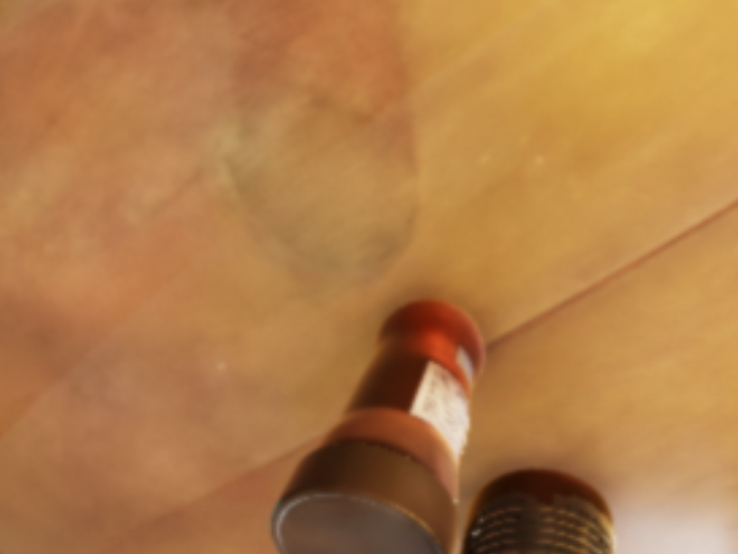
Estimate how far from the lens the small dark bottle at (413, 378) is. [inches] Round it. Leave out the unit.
8
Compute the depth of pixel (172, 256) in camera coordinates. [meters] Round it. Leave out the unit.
0.29
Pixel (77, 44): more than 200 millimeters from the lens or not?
yes
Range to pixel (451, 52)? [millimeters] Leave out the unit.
221
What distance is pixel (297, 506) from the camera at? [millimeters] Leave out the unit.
168
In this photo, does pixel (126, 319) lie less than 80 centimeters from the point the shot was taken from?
yes
